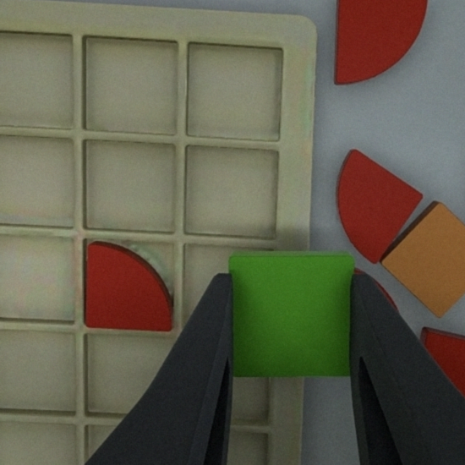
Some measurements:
approach-axis distance from the fingertips to the red tile at pixel (368, 46) = 7 centimeters
distance camera to the orange square tile at pixel (423, 267) = 14 centimeters
forward gap from fingertips along the gripper's axis to the red quarter circle tile at pixel (388, 199) = 4 centimeters
side shift to align with the orange square tile at pixel (423, 267) = 4 centimeters to the right
